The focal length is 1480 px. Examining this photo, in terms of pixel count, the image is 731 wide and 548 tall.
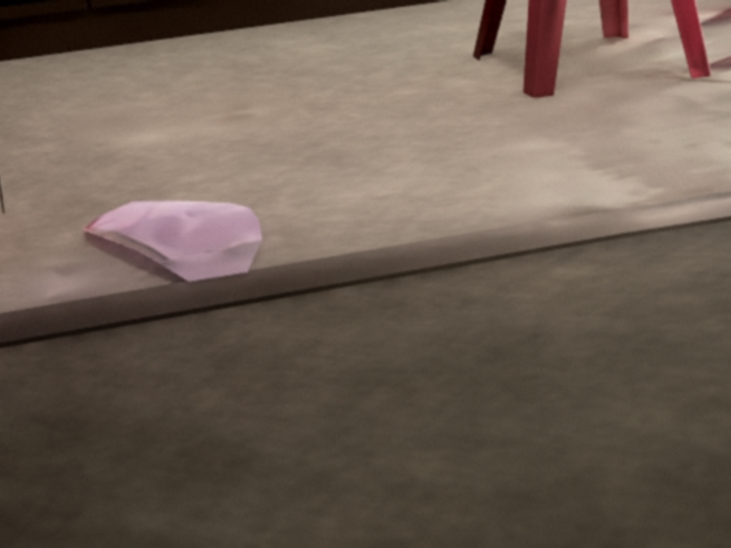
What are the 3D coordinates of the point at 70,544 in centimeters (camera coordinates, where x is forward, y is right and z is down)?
(156.7, -31.2, 28.7)

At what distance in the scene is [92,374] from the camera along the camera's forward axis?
1.935 metres

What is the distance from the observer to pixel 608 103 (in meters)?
2.919

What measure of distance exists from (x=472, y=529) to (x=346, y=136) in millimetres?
1372

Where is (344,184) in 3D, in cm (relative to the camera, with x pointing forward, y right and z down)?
(256.4, -3.6, -15.6)

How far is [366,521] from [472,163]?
116.1cm

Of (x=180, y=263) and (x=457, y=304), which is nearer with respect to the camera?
(x=457, y=304)

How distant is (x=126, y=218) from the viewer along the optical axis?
2.402 meters

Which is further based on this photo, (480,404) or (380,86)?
(380,86)

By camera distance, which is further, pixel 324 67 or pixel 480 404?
pixel 324 67

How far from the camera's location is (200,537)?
5.140 ft

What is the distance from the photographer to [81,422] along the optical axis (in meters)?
1.815

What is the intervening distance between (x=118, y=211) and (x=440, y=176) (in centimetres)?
55.9

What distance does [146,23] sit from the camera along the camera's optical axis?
3556 millimetres

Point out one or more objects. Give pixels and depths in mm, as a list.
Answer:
- dark red stool (542,54): 2962 mm
- pink-lilac paper (232,247): 2278 mm

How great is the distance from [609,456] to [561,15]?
147.5 centimetres

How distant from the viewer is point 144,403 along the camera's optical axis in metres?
1.853

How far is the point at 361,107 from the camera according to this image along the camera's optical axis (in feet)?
9.776
